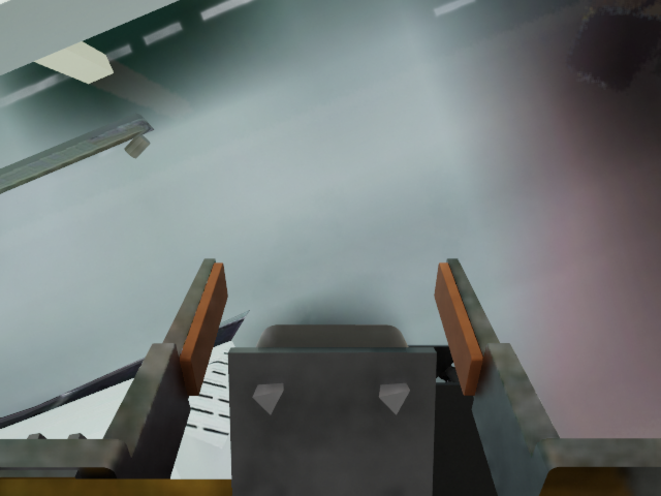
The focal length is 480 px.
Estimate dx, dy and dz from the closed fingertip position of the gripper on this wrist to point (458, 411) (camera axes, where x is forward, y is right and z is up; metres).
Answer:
(0.625, 0.211, -0.260)

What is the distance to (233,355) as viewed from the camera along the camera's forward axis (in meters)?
0.062

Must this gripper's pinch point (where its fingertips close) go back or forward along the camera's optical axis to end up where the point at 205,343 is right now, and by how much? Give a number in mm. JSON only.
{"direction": "back", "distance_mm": 29}

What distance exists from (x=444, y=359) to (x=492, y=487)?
0.246 m

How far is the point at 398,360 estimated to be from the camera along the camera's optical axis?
0.204 feet

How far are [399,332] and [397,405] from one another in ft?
0.058

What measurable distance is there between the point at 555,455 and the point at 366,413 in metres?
0.049

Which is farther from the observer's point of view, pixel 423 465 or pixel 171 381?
pixel 171 381

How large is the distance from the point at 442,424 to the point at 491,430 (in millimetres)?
736

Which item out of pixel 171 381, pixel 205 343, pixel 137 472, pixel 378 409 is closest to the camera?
pixel 378 409

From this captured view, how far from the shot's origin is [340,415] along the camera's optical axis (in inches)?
2.49

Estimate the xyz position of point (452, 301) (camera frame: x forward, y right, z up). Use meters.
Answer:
(0.148, 0.038, -0.016)

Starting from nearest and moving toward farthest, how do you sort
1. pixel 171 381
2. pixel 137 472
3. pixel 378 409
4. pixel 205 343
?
pixel 378 409
pixel 137 472
pixel 171 381
pixel 205 343

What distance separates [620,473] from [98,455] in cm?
9.7

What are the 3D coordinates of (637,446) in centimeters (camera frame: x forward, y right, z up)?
(9.2, 5.9, -3.8)

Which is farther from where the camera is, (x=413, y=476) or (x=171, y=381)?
(x=171, y=381)

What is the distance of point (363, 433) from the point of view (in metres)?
0.064

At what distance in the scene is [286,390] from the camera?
0.206 ft

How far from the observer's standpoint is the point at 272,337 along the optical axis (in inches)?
2.88

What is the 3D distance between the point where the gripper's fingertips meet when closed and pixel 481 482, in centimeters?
79.1

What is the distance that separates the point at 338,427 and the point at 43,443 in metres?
0.065

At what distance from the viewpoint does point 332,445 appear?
2.52 inches

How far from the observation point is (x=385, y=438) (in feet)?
0.209

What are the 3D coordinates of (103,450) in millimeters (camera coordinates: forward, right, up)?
(91, -43, -38)

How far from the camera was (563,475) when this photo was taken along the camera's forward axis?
9.0 centimetres

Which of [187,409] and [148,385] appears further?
[187,409]

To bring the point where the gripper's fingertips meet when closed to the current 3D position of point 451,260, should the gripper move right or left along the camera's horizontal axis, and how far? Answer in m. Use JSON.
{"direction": "right", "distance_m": 0.042}
